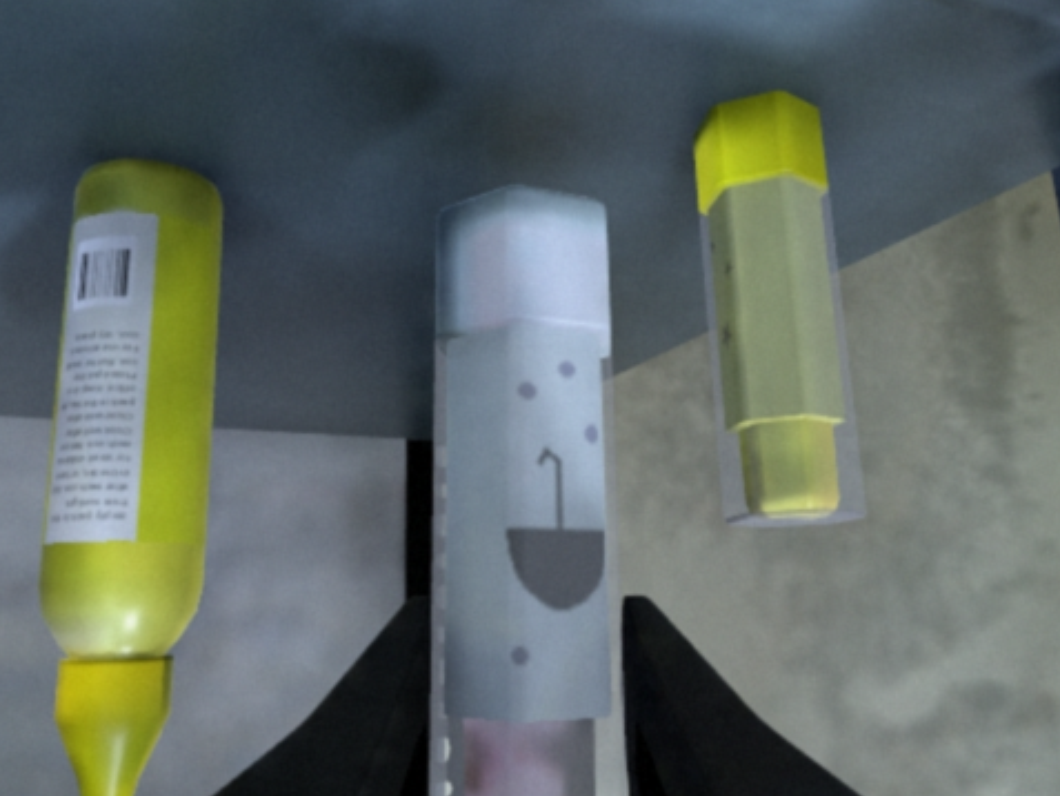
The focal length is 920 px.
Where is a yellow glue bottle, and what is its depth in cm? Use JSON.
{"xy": [107, 450], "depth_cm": 16.6}
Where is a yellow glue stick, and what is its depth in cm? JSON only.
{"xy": [750, 136], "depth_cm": 16.3}
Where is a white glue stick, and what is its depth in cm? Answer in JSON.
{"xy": [483, 247], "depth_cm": 10.7}
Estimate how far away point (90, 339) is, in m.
0.171
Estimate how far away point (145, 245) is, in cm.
17.6
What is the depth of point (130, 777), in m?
0.164
